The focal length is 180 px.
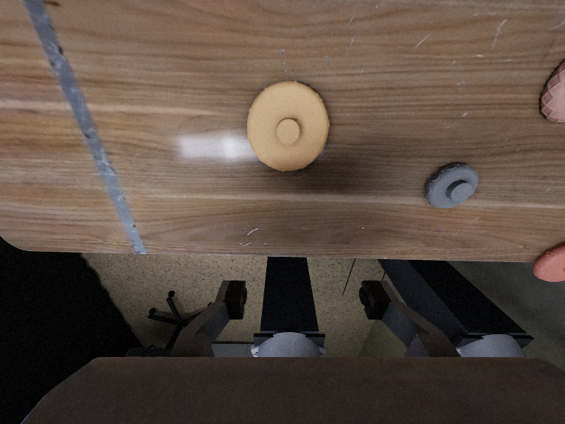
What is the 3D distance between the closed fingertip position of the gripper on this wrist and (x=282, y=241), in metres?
0.173

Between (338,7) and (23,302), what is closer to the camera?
(338,7)

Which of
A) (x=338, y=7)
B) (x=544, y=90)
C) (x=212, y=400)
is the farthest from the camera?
(x=544, y=90)

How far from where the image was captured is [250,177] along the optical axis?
0.243m

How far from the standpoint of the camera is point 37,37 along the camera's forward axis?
17.6 cm

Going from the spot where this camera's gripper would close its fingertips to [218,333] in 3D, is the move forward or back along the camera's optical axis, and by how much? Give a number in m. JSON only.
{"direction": "back", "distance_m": 0.019}

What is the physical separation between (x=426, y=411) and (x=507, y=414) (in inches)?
1.03

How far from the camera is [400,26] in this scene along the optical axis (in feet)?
0.566

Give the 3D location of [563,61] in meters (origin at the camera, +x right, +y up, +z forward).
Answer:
(0.289, 0.155, 0.185)

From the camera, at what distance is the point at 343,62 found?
0.608 ft

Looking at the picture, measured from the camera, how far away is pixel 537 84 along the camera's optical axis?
0.637ft

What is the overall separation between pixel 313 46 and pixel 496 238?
1.304 feet

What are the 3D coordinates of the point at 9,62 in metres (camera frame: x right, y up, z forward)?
(-0.281, 0.154, 0.185)

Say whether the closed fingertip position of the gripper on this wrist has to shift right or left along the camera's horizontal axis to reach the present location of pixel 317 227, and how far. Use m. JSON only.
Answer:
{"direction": "right", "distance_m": 0.041}

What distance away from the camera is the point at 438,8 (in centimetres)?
16.6

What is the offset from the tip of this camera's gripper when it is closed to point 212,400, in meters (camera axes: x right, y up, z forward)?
(-0.038, -0.014, -0.063)

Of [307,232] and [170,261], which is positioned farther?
[170,261]

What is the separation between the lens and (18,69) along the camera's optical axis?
18.8 centimetres

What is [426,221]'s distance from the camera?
10.94 inches

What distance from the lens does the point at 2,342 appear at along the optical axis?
101.5 cm

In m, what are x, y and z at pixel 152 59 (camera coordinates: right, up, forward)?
(-0.133, 0.156, 0.184)

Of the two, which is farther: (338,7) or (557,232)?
(557,232)

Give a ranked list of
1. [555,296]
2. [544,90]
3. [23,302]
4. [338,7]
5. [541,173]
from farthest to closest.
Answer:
[23,302] > [555,296] > [541,173] > [544,90] > [338,7]

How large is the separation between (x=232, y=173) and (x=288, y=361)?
0.214 metres

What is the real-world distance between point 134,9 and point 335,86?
204mm

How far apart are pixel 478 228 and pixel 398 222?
131 mm
